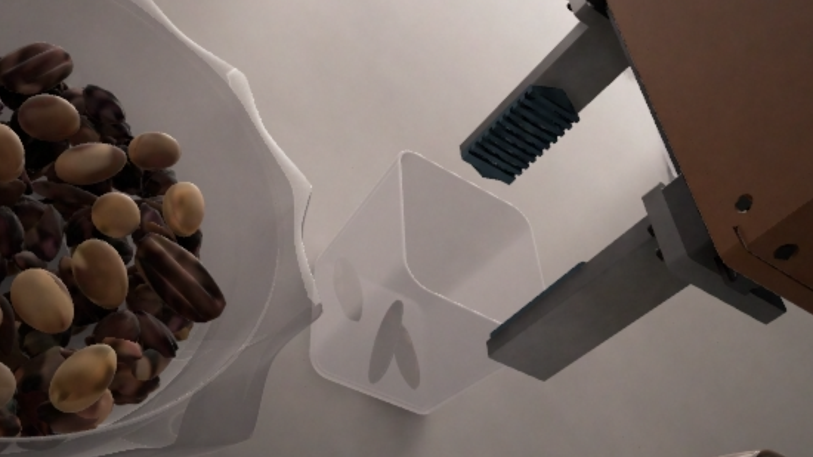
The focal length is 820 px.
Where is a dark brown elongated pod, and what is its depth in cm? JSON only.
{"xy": [176, 281], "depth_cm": 23.4}
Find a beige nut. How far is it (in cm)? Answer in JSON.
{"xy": [154, 154], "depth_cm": 25.4}
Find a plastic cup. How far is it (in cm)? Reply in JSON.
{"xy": [417, 306], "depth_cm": 25.7}
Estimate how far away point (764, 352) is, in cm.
53.2
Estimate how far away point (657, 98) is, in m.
0.220
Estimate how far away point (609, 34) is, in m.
0.284
